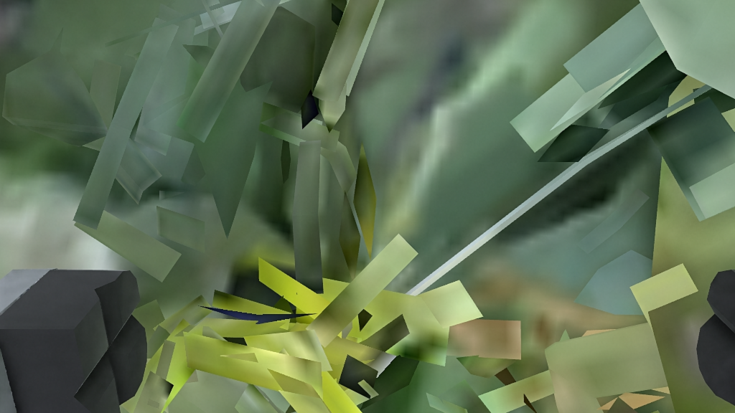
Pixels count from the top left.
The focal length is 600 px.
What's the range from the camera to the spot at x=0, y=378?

approx. 6.5 cm

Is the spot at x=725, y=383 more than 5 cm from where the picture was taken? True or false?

true

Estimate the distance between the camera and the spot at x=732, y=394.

approx. 7.9 cm

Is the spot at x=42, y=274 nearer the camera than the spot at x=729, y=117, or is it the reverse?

the spot at x=42, y=274

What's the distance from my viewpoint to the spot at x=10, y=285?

approx. 7.3 cm

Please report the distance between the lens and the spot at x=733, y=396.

approx. 7.9 cm

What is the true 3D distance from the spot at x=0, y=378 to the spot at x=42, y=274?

approx. 1.5 cm

